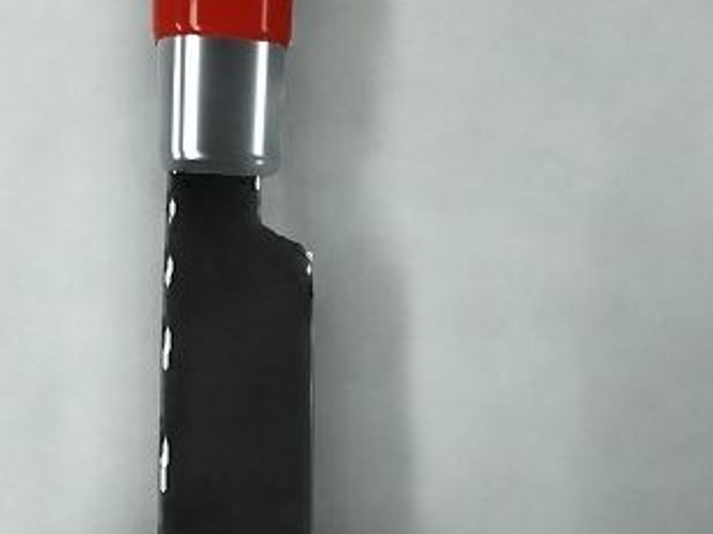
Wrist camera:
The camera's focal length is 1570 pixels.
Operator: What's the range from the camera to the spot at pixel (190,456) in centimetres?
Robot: Roughly 15.0cm
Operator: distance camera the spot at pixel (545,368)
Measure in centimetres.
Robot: Roughly 18.1cm
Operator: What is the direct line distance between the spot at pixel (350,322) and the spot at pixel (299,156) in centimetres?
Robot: Roughly 2.0cm
